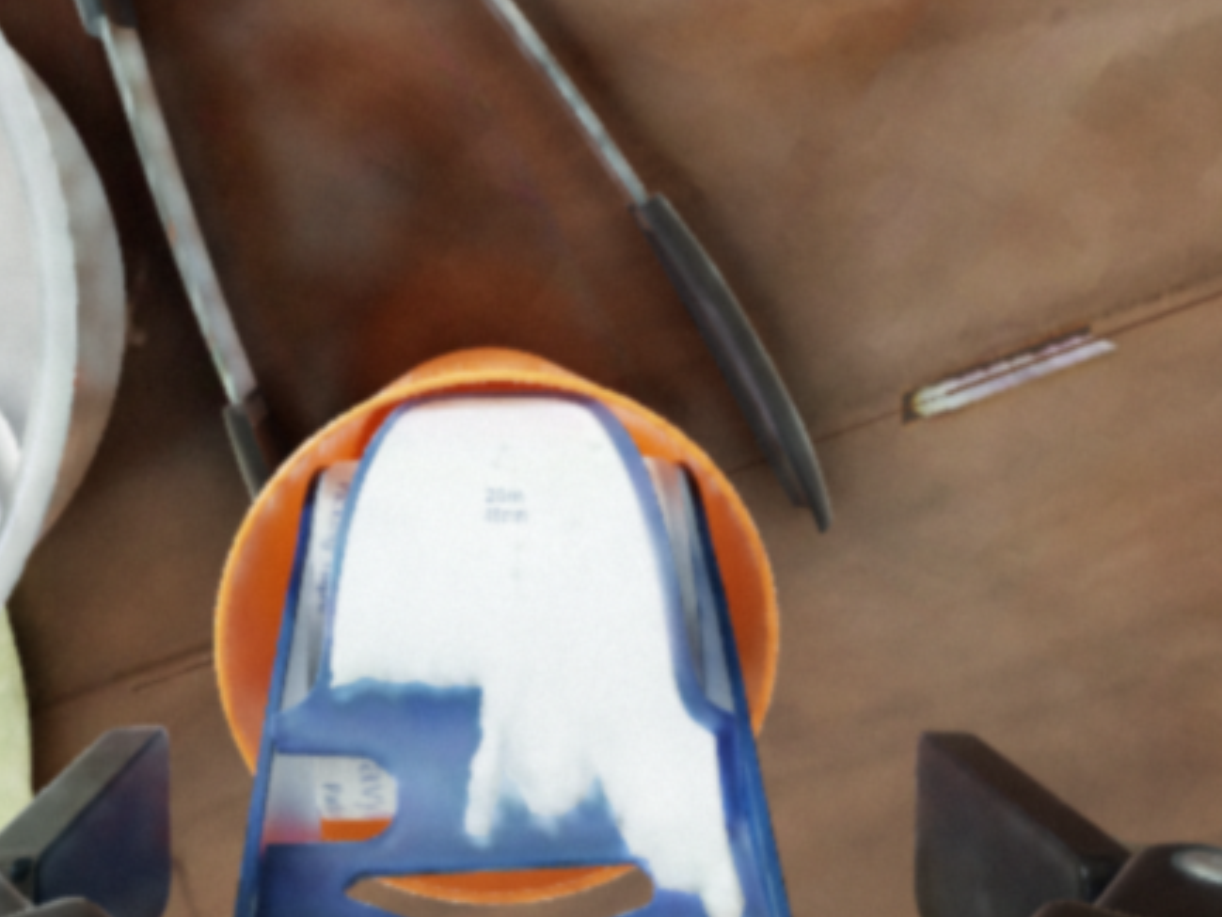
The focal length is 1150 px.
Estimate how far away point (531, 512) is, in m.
0.14
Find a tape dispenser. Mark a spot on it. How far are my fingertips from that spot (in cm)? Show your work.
Where the fingertips would meet: pixel (538, 769), depth ~ 14.6 cm
Tape dispenser: pixel (509, 557), depth ~ 13.3 cm
Ahead = object depth - fingertip depth = 13.3 - 14.6 = -1.3 cm
Right of the fingertips ~ -0.4 cm
Down from the fingertips ~ -2.9 cm
Total distance = sqrt(ahead**2 + right**2 + down**2) = sqrt((-1.3)**2 + (-0.4)**2 + (-2.9)**2) = 3.2 cm
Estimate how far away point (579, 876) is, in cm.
16.6
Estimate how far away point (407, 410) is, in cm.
15.4
